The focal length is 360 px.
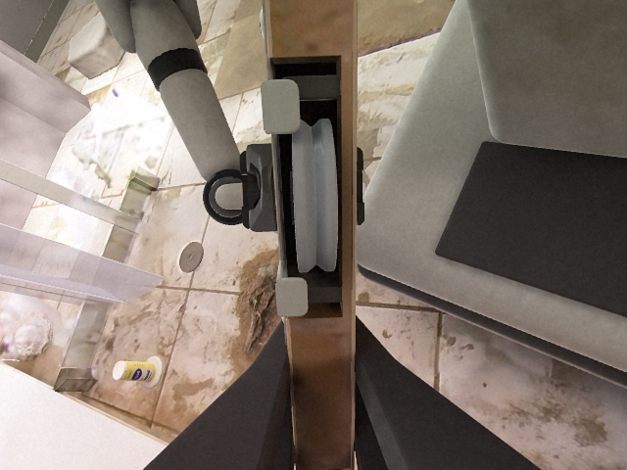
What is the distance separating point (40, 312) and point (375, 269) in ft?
4.181

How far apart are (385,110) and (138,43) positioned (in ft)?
1.713

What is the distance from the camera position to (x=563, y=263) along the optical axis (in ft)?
1.111

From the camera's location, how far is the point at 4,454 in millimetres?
894

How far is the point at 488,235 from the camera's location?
38.2 cm

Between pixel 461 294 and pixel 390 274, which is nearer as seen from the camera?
pixel 461 294

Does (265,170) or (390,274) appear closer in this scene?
(265,170)

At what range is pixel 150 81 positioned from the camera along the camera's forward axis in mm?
1442

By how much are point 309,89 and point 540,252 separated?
0.367 m

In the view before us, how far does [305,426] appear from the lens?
89mm

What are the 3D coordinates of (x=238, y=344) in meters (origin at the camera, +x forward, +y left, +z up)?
(0.754, 0.157, -0.229)

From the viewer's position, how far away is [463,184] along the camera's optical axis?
41.7 centimetres

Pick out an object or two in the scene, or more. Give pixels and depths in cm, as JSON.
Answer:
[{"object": "grey round disc", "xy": [192, 250], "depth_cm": 93.3}, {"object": "wooden board", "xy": [312, 169], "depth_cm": 6.1}]

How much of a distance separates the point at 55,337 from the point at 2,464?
34.3 centimetres

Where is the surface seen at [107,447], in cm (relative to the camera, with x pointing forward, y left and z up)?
(72.7, 41.8, -43.2)

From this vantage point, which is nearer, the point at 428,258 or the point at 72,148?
the point at 428,258

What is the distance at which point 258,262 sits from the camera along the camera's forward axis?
0.807 metres

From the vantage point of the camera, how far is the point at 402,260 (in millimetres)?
433
